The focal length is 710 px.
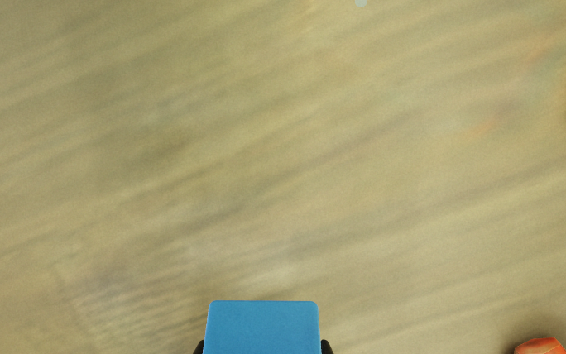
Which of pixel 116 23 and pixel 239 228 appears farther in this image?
pixel 239 228

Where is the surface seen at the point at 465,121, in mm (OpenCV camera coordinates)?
(52, -16, 205)

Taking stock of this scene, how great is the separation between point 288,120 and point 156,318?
0.280 ft

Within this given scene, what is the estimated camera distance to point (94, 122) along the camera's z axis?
0.674ft

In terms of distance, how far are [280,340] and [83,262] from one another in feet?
0.258

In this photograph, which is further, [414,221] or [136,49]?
[414,221]

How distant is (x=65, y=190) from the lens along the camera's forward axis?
0.709ft

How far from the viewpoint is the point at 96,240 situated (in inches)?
8.86

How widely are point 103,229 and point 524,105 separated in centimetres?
13.1

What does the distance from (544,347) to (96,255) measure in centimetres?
14.8

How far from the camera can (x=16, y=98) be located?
0.202m

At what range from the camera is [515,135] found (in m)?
0.208

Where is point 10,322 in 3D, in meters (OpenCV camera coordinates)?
(-0.092, 0.049, 0.241)

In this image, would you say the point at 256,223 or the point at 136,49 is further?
the point at 256,223

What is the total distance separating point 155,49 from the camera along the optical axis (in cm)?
19.5

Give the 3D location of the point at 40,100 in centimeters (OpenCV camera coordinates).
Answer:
(-6.9, -2.2, 20.2)

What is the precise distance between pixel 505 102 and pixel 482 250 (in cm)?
5.1

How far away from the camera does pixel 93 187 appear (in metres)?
0.216

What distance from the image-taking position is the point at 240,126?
20.6 centimetres

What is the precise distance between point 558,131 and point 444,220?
42mm

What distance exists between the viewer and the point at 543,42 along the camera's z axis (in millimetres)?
194
